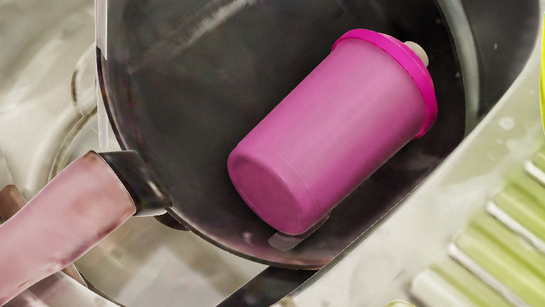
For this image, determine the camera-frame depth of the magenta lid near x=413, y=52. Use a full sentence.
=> In camera coordinates, the magenta lid near x=413, y=52 has a depth of 88.4 cm.
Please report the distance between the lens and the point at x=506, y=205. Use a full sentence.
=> The point at x=506, y=205 appears at a camera distance of 79.5 cm.
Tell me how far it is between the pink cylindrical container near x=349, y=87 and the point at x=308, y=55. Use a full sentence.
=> In the real scene, the pink cylindrical container near x=349, y=87 and the point at x=308, y=55 are separated by 8.2 cm, point to point.
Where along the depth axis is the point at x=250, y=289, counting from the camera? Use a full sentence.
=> The point at x=250, y=289 has a depth from the camera of 87.0 cm.
